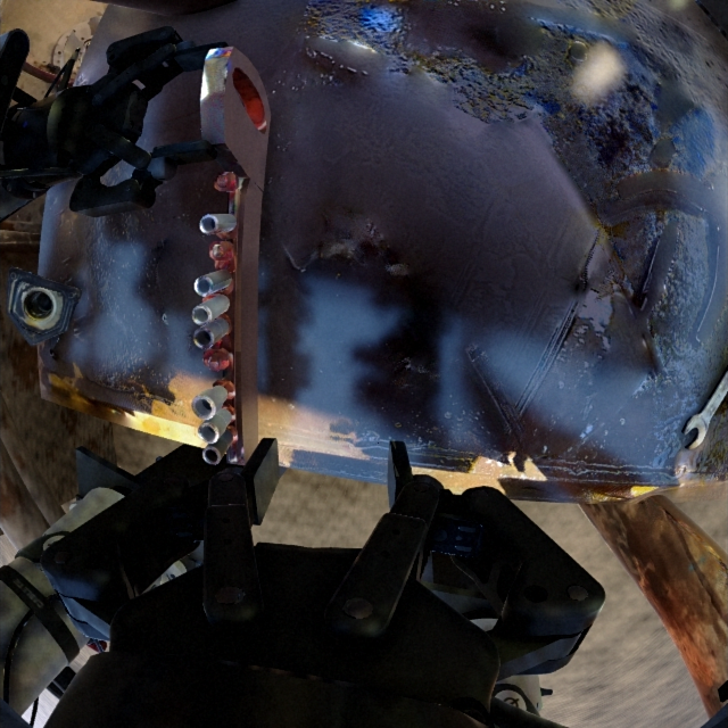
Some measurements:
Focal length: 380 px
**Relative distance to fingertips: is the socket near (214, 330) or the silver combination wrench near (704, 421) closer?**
The socket.

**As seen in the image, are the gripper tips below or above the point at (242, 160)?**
Below.

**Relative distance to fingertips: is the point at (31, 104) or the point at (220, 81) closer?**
The point at (220, 81).

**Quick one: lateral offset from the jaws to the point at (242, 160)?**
Left: 7.0 centimeters.

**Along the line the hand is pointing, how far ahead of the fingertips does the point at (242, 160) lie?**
9.5 centimeters.

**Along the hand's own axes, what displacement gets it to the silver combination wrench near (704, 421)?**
Right: 36.9 centimeters, down: 4.2 centimeters and forward: 10.7 centimeters.

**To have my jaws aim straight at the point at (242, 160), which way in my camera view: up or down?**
Up.

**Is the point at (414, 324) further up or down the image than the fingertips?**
Up.

